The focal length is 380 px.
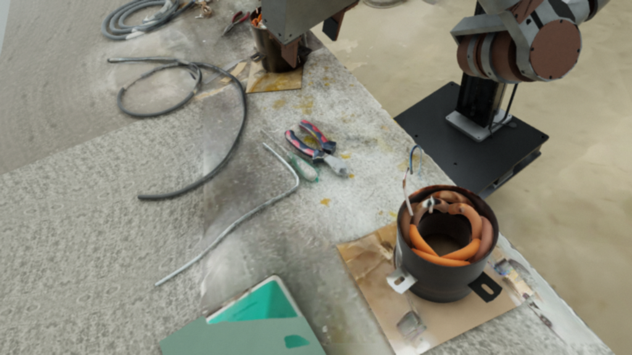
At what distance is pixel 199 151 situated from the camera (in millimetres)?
797

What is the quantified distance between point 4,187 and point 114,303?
440 millimetres

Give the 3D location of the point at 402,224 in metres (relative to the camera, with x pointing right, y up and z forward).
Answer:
(0.113, -0.061, 0.495)

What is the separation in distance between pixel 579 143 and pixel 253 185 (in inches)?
70.30

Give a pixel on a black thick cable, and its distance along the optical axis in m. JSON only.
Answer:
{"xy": [240, 85], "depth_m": 0.894}

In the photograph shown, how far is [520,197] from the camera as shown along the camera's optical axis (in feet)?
5.557

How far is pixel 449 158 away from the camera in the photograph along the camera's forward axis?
1405 millimetres

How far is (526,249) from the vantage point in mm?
1542

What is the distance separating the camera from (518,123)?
1463 mm

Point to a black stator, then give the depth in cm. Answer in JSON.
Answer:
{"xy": [429, 201], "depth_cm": 50.9}

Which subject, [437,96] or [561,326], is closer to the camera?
[561,326]

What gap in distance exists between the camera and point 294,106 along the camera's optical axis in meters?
0.842

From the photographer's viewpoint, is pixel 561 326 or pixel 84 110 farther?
pixel 84 110

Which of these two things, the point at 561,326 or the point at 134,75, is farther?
the point at 134,75

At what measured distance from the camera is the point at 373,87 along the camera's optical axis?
2.300m

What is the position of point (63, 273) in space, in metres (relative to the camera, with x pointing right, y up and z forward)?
(-0.435, -0.166, 0.655)

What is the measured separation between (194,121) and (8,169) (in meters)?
0.421

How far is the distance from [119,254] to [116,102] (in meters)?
0.456

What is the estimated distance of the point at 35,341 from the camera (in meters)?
0.587

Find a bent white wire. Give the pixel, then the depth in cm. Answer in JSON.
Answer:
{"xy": [263, 144], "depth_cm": 77.5}
